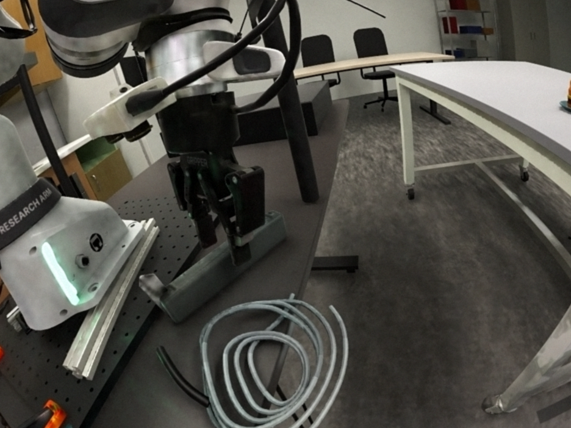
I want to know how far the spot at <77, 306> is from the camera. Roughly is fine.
The depth is 25 cm.
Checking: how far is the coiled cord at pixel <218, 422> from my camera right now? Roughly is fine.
Close to 18 cm.
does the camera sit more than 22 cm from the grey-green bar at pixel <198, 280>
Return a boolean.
True
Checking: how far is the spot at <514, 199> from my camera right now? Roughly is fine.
Somewhere near 113 cm.
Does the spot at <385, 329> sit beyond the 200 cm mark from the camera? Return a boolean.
False
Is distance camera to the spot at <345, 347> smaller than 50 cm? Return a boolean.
True
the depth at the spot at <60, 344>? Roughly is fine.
26 cm or so.
